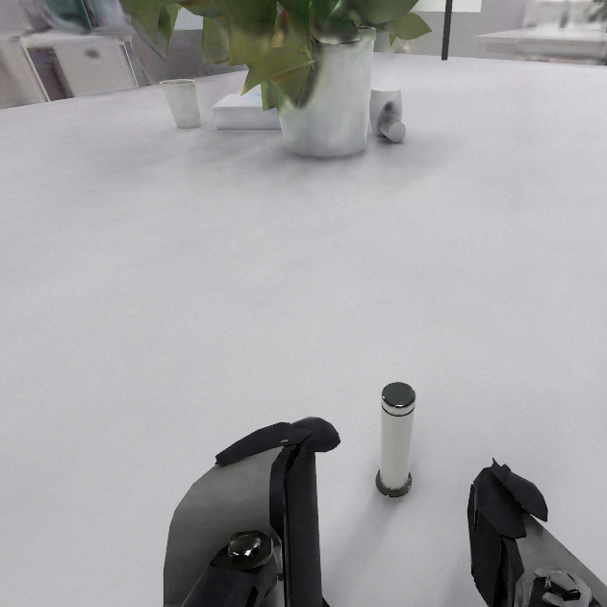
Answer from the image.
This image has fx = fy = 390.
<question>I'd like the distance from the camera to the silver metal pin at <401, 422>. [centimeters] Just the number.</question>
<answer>12.7</answer>
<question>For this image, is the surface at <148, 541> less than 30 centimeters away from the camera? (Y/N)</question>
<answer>Y</answer>
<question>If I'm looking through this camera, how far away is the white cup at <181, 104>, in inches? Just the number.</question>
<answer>27.1</answer>
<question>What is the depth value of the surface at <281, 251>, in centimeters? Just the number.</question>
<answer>34.3</answer>
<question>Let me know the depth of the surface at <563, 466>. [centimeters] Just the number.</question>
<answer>15.2</answer>
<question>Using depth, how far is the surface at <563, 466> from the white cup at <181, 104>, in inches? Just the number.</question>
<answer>28.3</answer>
